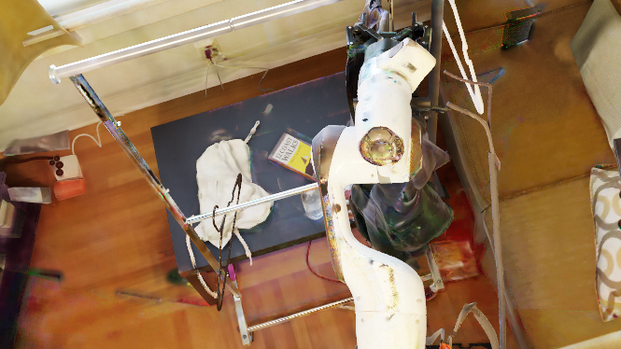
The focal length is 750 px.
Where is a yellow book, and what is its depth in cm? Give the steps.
Location: (295, 160)
Endpoints: (291, 170), (304, 141)
Apparent size = √((304 − 291)² + (170 − 141)²) = 32 px
True size ≈ 11.1 cm
Depth = focal length × true size ÷ apparent size = 750 × 11.1 ÷ 32 = 260.2 cm
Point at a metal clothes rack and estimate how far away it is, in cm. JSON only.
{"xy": [134, 53], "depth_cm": 134.7}
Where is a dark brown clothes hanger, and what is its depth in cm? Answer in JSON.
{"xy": [219, 302], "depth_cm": 213.6}
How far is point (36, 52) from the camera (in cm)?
257.9
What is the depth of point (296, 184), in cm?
250.1
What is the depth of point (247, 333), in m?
2.639
